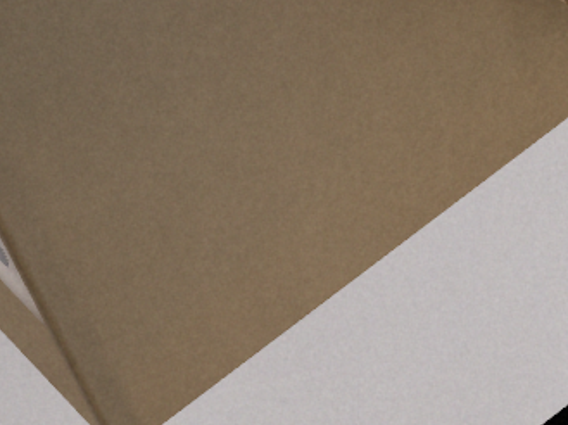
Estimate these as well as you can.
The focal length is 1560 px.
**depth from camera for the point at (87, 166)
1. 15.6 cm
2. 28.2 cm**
2

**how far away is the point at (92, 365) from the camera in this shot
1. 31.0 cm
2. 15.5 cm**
1

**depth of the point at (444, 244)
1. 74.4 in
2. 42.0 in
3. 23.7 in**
3

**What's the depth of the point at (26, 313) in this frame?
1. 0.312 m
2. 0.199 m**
1

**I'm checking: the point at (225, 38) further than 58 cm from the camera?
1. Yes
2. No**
2

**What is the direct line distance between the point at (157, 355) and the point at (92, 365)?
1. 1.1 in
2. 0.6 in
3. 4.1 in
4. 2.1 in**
2

